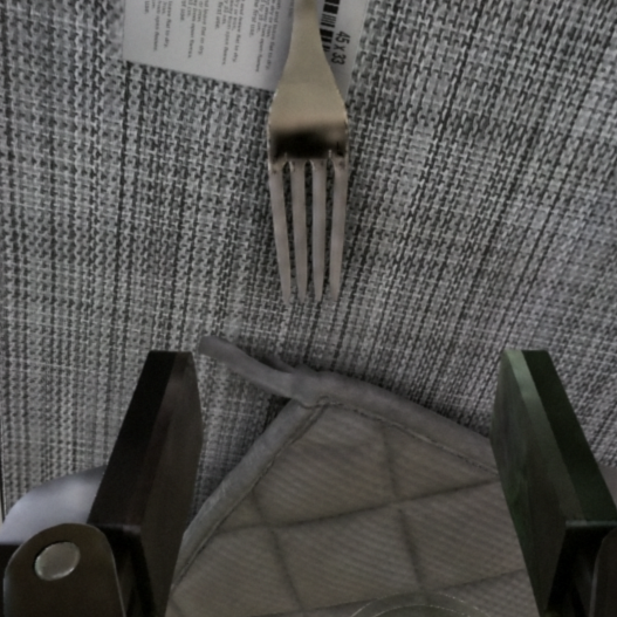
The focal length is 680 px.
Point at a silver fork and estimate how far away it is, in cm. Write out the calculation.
Location: (309, 124)
Edges: (268, 119), (347, 119)
Span in pixels = 347 - 268 = 79 px
Real span ≈ 2.2 cm
Distance = focal length · real span / span in pixels = 680 · 2.2 / 79 = 18.9 cm
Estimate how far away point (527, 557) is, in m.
0.105
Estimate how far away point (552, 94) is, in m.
0.189
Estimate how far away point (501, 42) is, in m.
0.181
